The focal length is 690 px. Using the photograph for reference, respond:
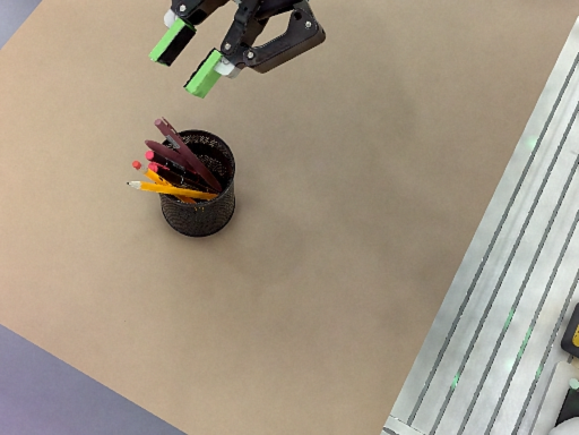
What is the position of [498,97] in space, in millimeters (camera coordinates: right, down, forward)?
(261, -149, 857)

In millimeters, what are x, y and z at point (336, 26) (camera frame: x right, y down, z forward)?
(60, -243, 875)

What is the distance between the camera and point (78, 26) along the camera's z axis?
846mm

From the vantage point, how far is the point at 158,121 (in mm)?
660

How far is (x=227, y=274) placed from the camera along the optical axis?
75.3cm

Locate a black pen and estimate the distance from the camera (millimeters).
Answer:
(180, 169), 720 millimeters

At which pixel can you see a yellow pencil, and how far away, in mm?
[140,165], 628 mm

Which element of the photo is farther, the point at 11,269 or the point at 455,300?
the point at 455,300

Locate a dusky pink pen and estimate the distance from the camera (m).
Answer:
[210,180], 0.753 m

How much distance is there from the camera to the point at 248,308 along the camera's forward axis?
74.2 cm

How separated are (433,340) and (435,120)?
27.9cm

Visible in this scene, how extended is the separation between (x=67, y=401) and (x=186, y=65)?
0.99m

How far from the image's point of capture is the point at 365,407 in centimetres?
71.5

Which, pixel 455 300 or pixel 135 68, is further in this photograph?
pixel 455 300

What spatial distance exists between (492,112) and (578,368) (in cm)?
34.0

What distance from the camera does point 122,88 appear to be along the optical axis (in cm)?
82.1

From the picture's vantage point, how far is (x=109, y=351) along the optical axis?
2.345 feet

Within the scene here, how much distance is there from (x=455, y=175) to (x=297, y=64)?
0.24 m

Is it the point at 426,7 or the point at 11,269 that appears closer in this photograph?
the point at 11,269

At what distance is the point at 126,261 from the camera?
2.459ft
